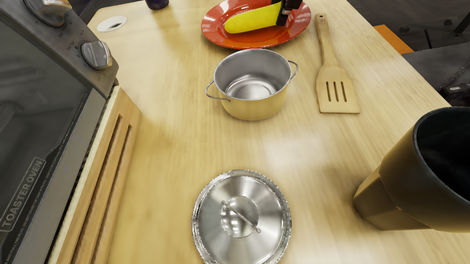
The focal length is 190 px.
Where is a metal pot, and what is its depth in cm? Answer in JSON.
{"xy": [256, 70], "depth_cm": 35.5}
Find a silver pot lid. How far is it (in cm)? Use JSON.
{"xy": [234, 206], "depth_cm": 23.2}
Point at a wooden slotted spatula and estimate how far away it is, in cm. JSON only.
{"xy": [332, 69], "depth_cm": 33.5}
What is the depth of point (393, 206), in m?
0.15
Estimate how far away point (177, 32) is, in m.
0.49
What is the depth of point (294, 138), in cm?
27.8
